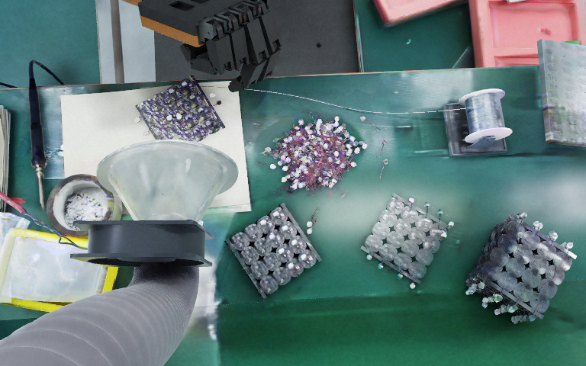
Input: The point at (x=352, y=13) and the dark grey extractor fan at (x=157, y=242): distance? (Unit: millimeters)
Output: 987
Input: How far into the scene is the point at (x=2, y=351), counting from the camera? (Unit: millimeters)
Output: 275
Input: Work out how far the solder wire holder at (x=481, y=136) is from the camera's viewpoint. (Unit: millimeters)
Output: 937
